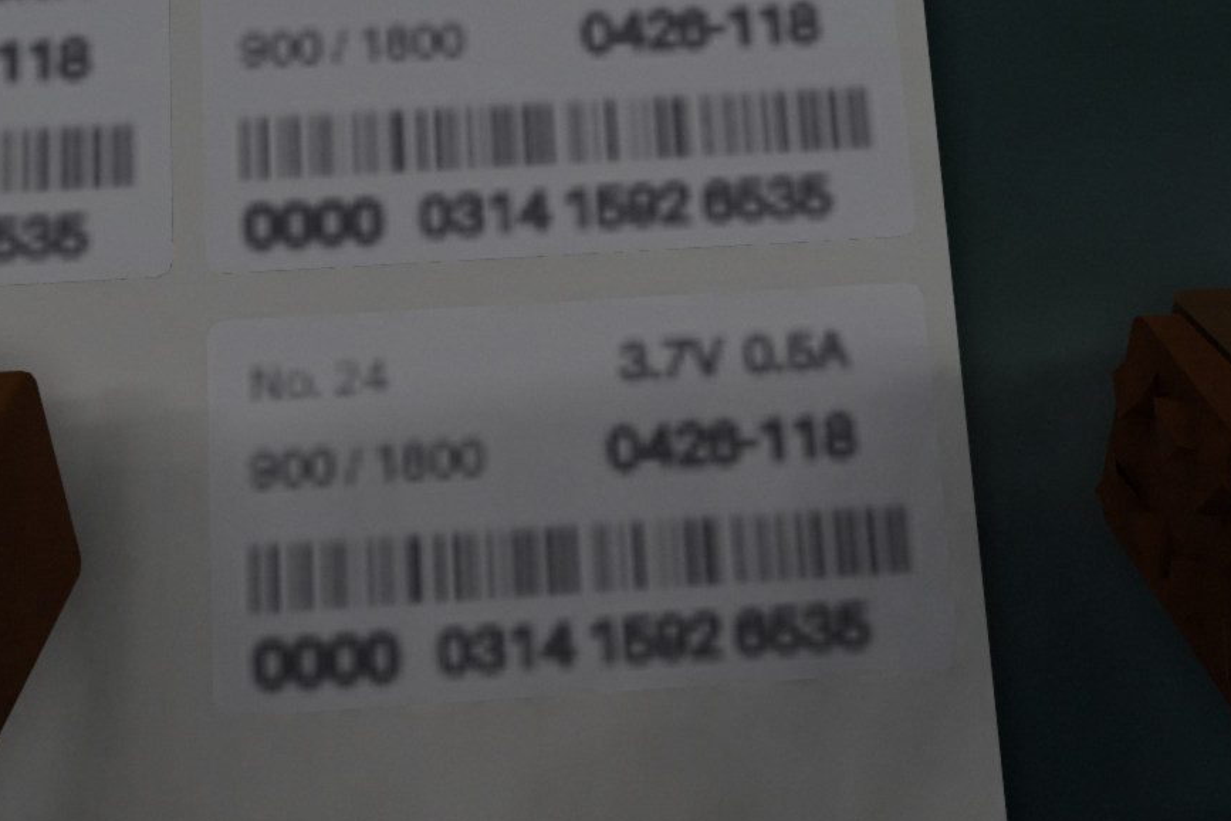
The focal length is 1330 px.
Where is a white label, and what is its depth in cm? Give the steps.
Location: (554, 443)
Edge pixels: (210, 519), (939, 471)
Apparent size = √((939 - 210)² + (519 - 471)²) = 731 px
Real size ≈ 4.5 cm
Depth = focal length · real size / apparent size = 1330 · 4.5 / 731 = 8.2 cm
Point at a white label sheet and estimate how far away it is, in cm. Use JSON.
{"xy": [659, 817], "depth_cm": 7.9}
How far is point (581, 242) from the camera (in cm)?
8.4
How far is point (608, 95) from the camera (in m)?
0.085
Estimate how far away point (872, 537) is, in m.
0.082
